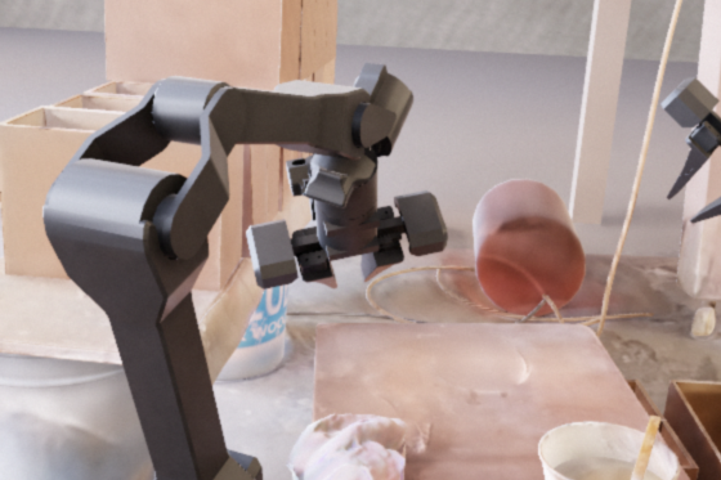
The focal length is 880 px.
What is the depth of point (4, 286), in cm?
110.4
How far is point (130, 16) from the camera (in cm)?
137.9
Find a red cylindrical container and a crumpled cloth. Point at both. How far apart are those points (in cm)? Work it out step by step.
Red cylindrical container: at (551, 251), depth ≈ 211.4 cm
Crumpled cloth: at (357, 475), depth ≈ 77.7 cm
Difference in the image plane ≈ 43.3 cm
Depth difference = 211.4 - 77.7 = 133.7 cm
Total distance = sqrt(difference in the image plane^2 + depth difference^2) = sqrt(43.3^2 + 133.7^2) = 140.5 cm
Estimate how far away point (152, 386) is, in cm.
54.6
